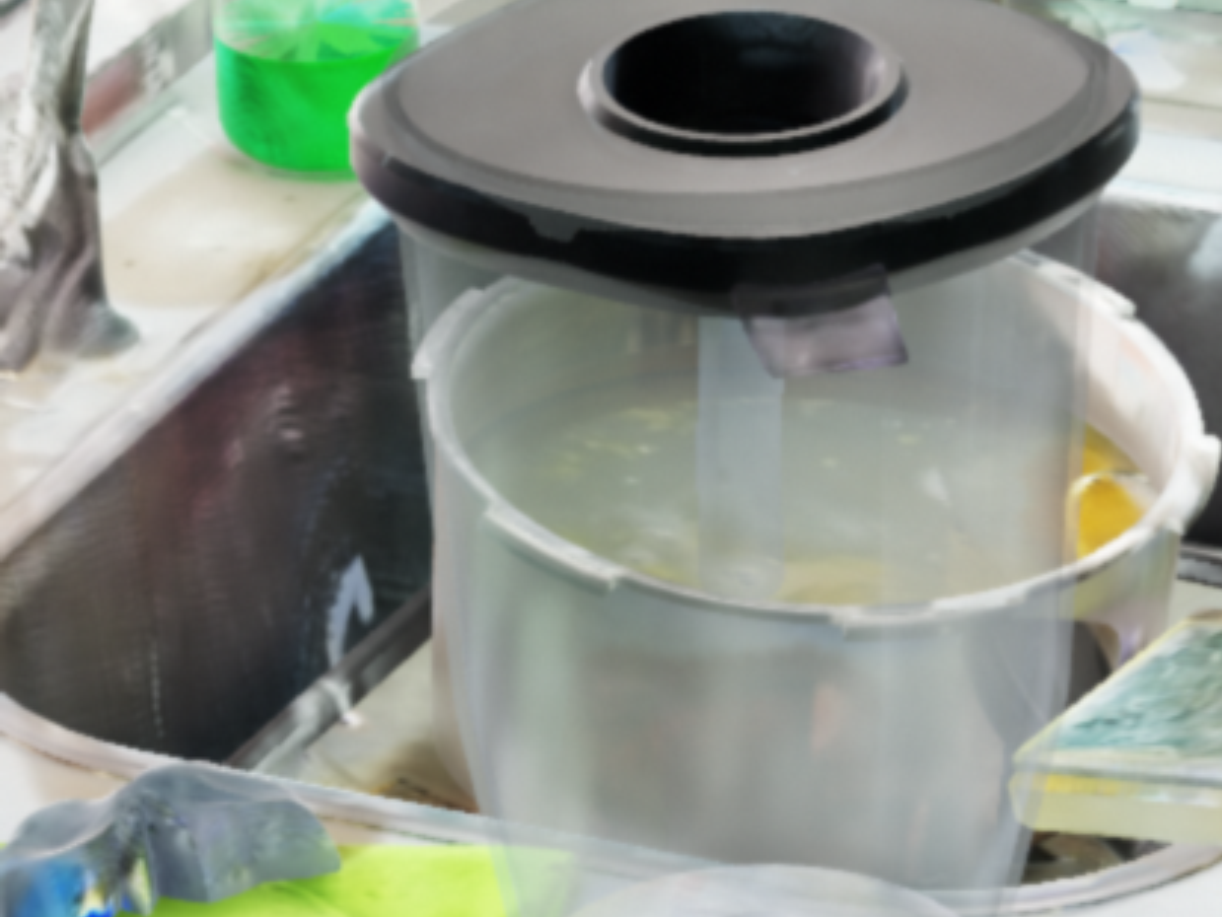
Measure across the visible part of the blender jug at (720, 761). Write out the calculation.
Real size ≈ 12.6 cm
Opposite edges: (470, 769), (1052, 751)
Apparent size = √((1052 - 470)² + (769 - 751)²) = 582 px
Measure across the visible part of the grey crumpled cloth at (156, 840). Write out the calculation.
Real size ≈ 3.1 cm
Opposite edges: (139, 774), (172, 898)
Apparent size = √((172 - 139)² + (898 - 774)²) = 128 px
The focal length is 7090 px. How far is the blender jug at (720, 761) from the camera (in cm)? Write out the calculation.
Distance from the camera = focal length · real size / apparent size = 7090 · 12.6 / 582 = 153.5 cm
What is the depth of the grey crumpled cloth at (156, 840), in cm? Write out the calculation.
Distance from the camera = focal length · real size / apparent size = 7090 · 3.1 / 128 = 171.7 cm
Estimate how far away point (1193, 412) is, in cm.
197.7
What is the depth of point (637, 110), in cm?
150.4
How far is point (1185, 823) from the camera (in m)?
1.628
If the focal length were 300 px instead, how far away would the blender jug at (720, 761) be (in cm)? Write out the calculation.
Distance from the camera = focal length · real size / apparent size = 300 · 12.6 / 582 = 6.5 cm
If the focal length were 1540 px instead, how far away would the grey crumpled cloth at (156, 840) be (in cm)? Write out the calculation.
Distance from the camera = focal length · real size / apparent size = 1540 · 3.1 / 128 = 37.3 cm
